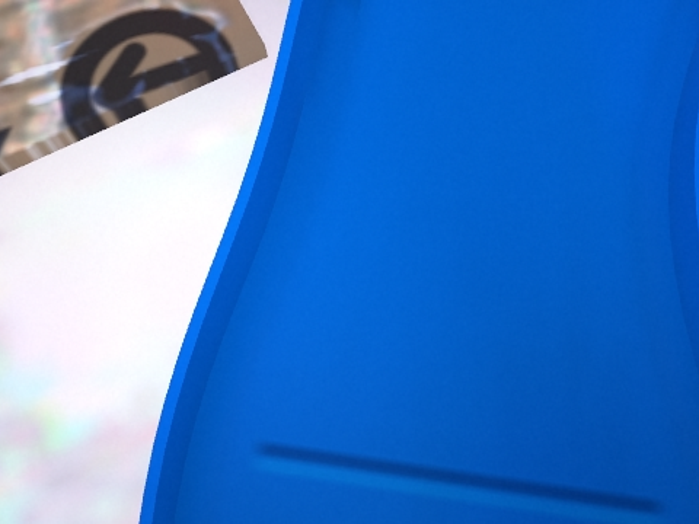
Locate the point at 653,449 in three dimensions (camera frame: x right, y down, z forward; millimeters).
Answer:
(43, 27, 131)

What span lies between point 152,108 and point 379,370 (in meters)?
0.071

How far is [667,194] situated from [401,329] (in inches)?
1.76

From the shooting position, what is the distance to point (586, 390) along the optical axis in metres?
0.134

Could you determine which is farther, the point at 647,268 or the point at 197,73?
the point at 197,73

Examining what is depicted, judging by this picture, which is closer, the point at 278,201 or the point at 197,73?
the point at 278,201

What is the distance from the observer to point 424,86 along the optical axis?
14.9 centimetres

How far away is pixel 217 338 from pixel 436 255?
0.114 ft

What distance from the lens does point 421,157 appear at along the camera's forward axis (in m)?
0.146

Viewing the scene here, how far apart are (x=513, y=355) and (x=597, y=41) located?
0.053m

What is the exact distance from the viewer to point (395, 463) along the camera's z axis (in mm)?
134

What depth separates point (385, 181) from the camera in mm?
145

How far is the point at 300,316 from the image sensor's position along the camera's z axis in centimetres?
14.1

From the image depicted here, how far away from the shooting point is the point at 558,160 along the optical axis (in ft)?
0.472

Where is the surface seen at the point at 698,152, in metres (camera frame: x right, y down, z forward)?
(0.050, -0.016, 0.130)

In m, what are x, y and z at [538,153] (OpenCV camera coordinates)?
(0.029, -0.017, 0.144)

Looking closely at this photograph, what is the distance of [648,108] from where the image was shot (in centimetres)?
14.4

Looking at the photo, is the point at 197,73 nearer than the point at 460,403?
No

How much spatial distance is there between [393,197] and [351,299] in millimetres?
17

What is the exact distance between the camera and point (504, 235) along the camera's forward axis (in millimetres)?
142
